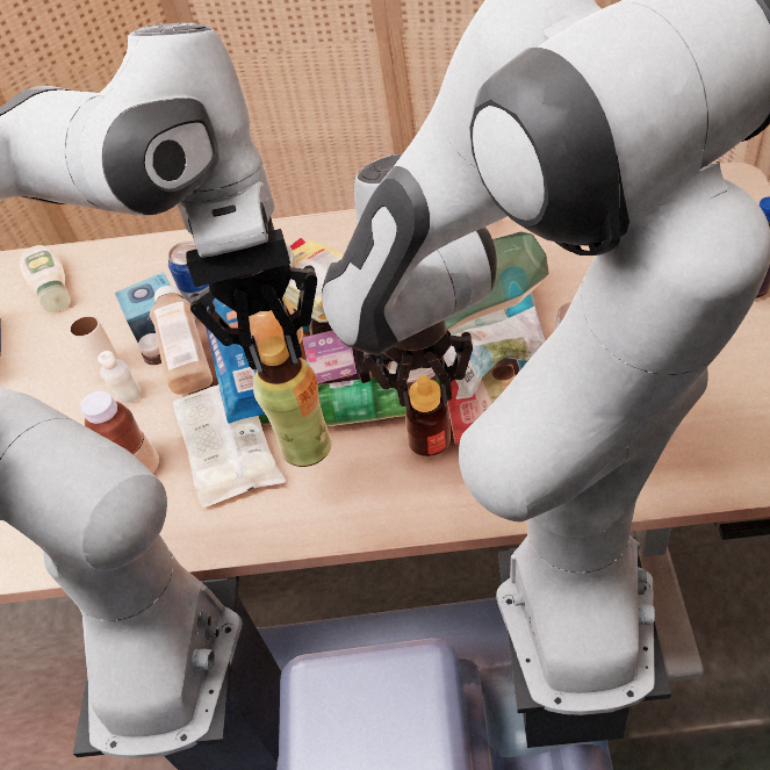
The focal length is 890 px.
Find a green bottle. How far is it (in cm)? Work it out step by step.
Location: (297, 398)
Edge pixels: (268, 418), (320, 406)
Size in the image = sqrt((320 - 268)^2 + (418 - 406)^2) = 53 px
True size ≈ 6.1 cm
Depth = focal length * true size / size in the image = 890 * 6.1 / 53 = 102.4 cm
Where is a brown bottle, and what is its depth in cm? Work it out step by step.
Location: (193, 374)
Edge pixels: (164, 295), (192, 391)
Size in the image = sqrt((192 - 164)^2 + (391 - 295)^2) = 100 px
True size ≈ 15.3 cm
Depth = focal length * true size / size in the image = 890 * 15.3 / 100 = 136.2 cm
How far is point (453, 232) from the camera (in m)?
0.71
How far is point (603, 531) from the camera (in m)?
0.87
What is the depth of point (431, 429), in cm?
117.0
